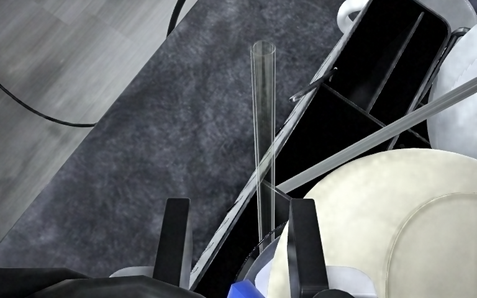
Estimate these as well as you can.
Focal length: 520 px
Would the clear straw near 263,156 remain out ahead of the end effector after it moves 8 inches forward?
[1] No [2] Yes
1
How much further along its pointing direction must the tool tip go to reach the level of the dark utensil near 330,81?
[1] 19.9 inches [2] 9.6 inches [3] 84.3 inches [4] 40.9 inches
2
Is the clear straw near 263,156 sitting left or right of the fingertips?
[1] right [2] left
1
Which way should I jog the tool to line it up with the dark utensil near 330,81, left or right?
[1] right [2] left
1
sideways offset the thin grey straw near 375,137 vs gripper
[1] 3.3 inches right [2] 3.3 inches left
1
Which way, and how far, should the hand shift sideways to be centered on pixel 230,115?
0.3 inches left
